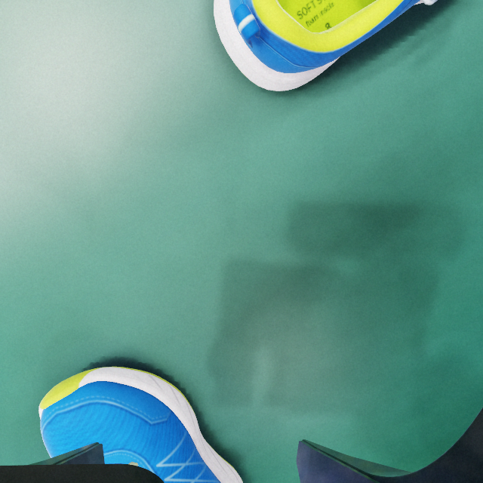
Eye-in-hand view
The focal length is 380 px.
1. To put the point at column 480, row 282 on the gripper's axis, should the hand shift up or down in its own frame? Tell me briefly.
It's up.
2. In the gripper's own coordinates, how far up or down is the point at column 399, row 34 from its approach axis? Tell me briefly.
156 mm up in the wrist view.
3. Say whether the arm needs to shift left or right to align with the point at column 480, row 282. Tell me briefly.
The point at column 480, row 282? right.
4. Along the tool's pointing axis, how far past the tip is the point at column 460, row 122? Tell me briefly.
Approx. 110 mm.
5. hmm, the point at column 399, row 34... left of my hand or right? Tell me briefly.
Right, that's it.
